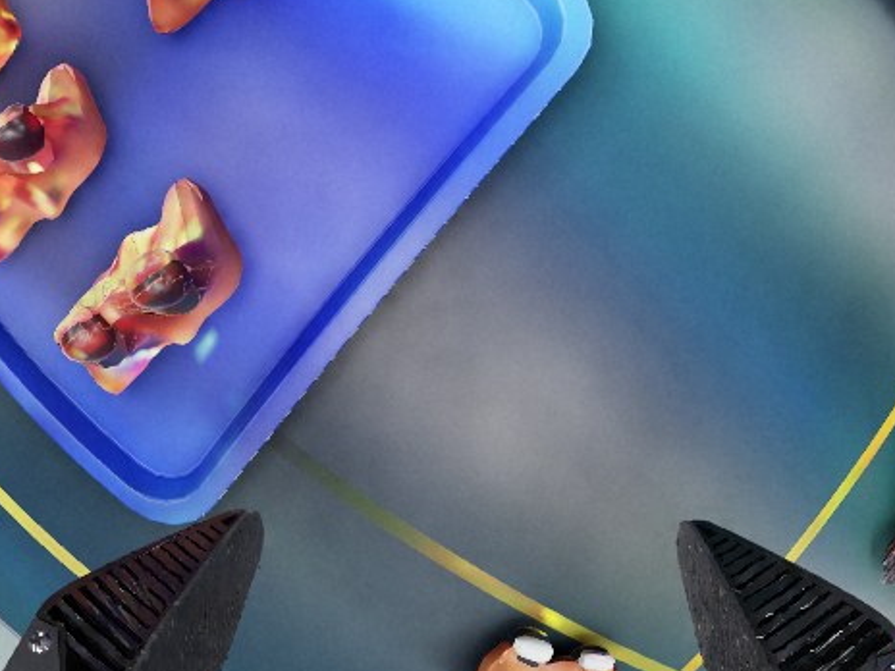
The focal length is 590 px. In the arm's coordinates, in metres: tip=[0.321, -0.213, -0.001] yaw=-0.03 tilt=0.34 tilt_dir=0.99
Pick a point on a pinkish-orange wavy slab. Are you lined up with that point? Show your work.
Pinkish-orange wavy slab: pixel (41, 164)
Spot straight below the gripper: (444, 394)
Gap right in the image ~ -0.136 m
Gap up in the image ~ 0.082 m
Image right, in the arm's axes = (cos(yaw), sin(yaw)) = (cos(-0.03), sin(-0.03)) = (1.000, -0.030)
Image up, in the arm's axes = (-sin(yaw), cos(yaw)) = (0.030, 1.000)
Move = gap right * image right + gap up * image up = -0.136 * (1.000, -0.030) + 0.082 * (0.030, 1.000) = (-0.134, 0.086) m
Target = tip + move = (0.321, -0.213) + (-0.134, 0.086) = (0.187, -0.127) m
Distance to move = sqrt((-0.134)**2 + 0.086**2) = 0.159 m
Lined up (within 0.02 m)? 0.159 >= 0.02, so no
